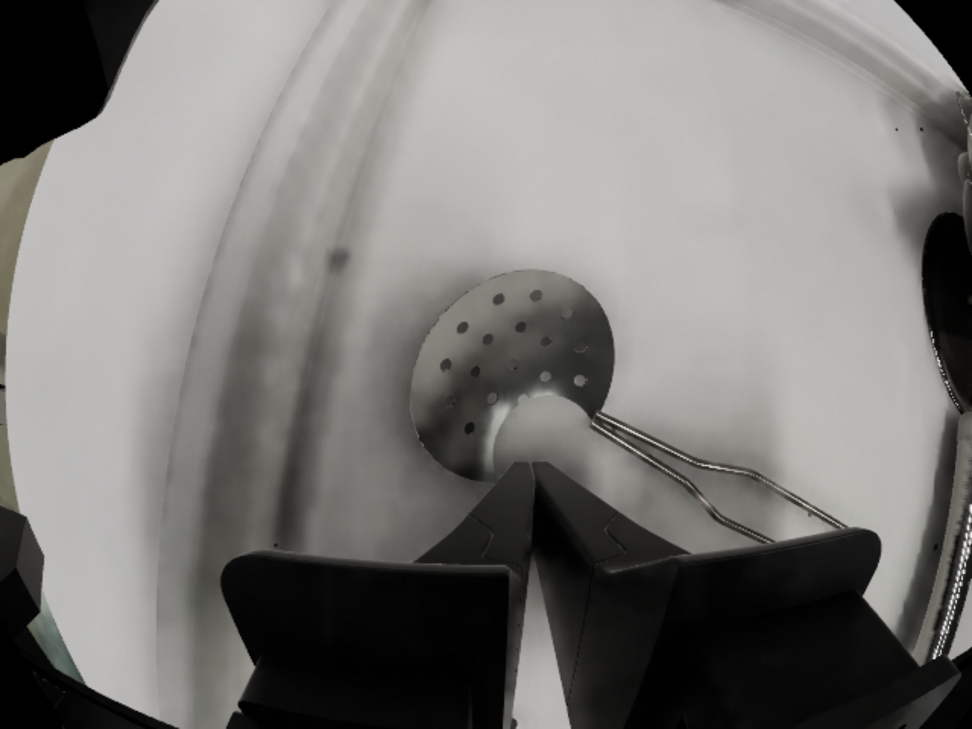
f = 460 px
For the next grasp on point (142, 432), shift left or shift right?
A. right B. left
B
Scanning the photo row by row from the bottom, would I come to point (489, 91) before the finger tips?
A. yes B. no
B
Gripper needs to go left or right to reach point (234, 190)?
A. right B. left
B
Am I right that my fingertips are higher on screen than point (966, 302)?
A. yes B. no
B
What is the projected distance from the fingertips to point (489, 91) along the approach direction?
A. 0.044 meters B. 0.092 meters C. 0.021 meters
A
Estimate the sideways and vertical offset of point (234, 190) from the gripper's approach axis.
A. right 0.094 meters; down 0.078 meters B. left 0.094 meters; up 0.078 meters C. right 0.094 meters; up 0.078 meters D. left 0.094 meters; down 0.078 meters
B
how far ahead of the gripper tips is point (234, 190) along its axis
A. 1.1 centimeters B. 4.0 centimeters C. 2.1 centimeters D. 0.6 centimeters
B
